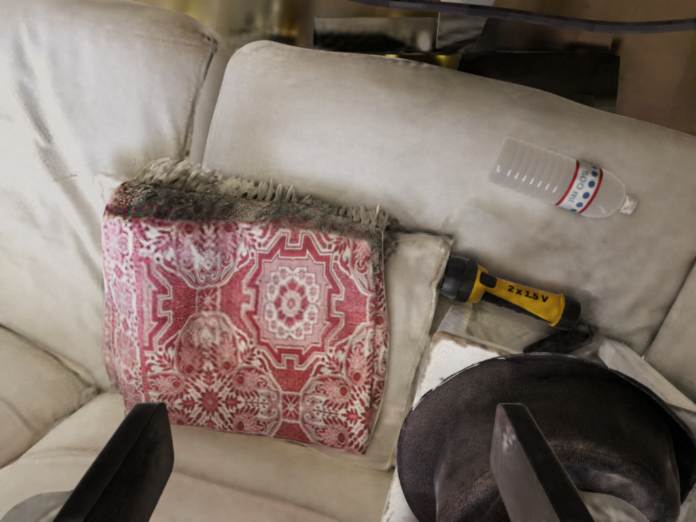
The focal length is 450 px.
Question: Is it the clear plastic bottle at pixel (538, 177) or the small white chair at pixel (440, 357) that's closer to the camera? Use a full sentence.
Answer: Weighing the clear plastic bottle at pixel (538, 177) against the small white chair at pixel (440, 357) for camera distance, the nearer is the small white chair.

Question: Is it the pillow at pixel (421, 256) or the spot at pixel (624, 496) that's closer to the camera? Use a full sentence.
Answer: Weighing the pillow at pixel (421, 256) against the spot at pixel (624, 496) for camera distance, the nearer is the spot at pixel (624, 496).

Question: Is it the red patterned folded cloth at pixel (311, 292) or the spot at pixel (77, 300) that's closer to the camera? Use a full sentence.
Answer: Weighing the red patterned folded cloth at pixel (311, 292) against the spot at pixel (77, 300) for camera distance, the nearer is the red patterned folded cloth at pixel (311, 292).

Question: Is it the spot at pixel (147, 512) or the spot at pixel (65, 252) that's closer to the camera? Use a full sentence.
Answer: Weighing the spot at pixel (147, 512) against the spot at pixel (65, 252) for camera distance, the nearer is the spot at pixel (147, 512).

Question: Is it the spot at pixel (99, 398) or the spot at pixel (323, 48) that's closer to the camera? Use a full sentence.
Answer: Weighing the spot at pixel (99, 398) against the spot at pixel (323, 48) for camera distance, the nearer is the spot at pixel (99, 398).

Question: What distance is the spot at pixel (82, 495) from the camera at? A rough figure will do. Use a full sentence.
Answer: The spot at pixel (82, 495) is at a depth of 9 centimeters.

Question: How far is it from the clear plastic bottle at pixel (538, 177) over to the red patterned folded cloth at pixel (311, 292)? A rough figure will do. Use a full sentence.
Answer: distance from the clear plastic bottle at pixel (538, 177) to the red patterned folded cloth at pixel (311, 292) is roughly 34 centimeters

